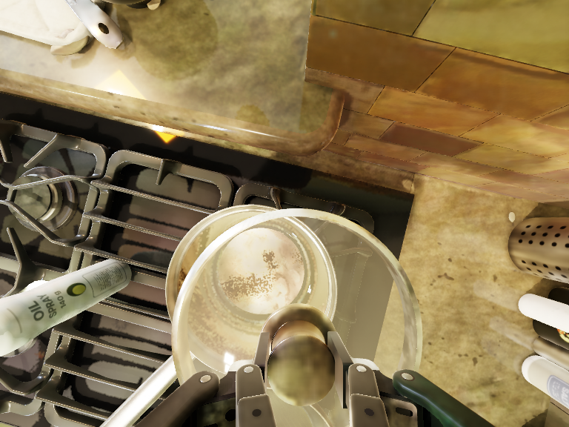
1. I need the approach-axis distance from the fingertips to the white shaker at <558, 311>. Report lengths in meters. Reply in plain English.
Along where the gripper points, the separation between its tips and the white shaker at <558, 311> is 0.168 m.
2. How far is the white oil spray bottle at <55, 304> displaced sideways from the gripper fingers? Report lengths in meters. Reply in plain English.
For the fingers to line up with the white oil spray bottle at <55, 304>, the hand should shift 0.262 m to the left.
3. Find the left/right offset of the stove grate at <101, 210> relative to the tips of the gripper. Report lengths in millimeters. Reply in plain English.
The lateral offset of the stove grate at <101, 210> from the gripper fingertips is 304 mm to the left.
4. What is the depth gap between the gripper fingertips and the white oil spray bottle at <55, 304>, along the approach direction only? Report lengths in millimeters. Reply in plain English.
In the gripper's forward direction, the gap from the tips to the white oil spray bottle at <55, 304> measures 95 mm.
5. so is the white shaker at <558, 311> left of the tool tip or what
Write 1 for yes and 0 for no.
0
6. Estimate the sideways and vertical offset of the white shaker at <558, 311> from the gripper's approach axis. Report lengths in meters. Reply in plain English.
The sideways and vertical offset from the gripper's axis to the white shaker at <558, 311> is 0.381 m to the right and 0.041 m down.
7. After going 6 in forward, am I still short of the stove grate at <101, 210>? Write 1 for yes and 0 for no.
1
